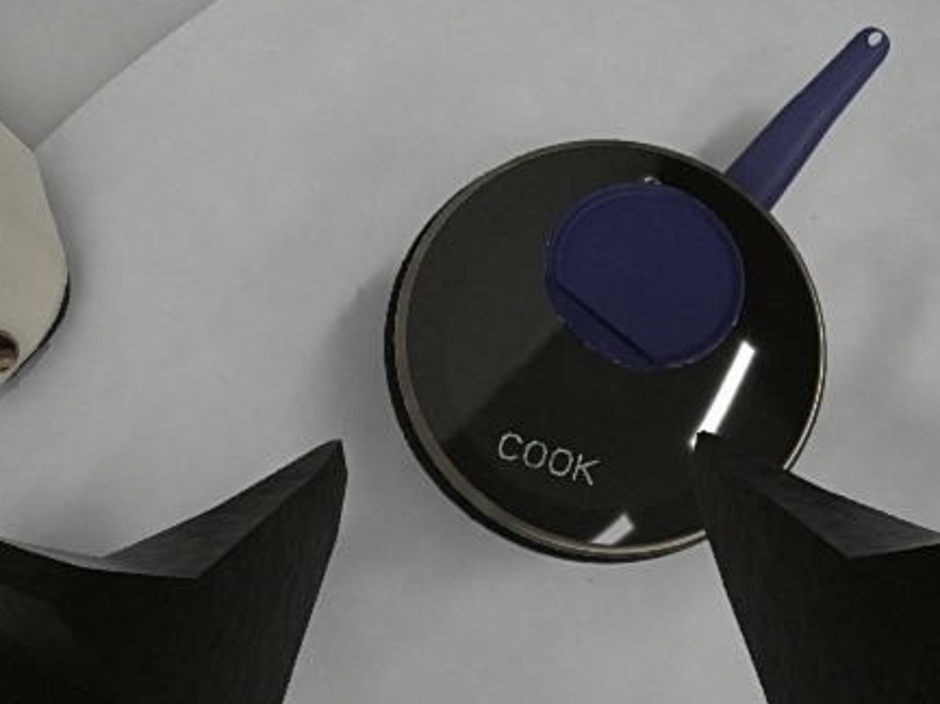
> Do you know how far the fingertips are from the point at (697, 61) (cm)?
34.4 centimetres.
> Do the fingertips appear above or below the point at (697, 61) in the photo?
Below.
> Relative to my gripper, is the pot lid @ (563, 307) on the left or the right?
Right.
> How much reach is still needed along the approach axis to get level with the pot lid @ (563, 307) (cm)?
4.6 centimetres.
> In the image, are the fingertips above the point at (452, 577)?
Yes.
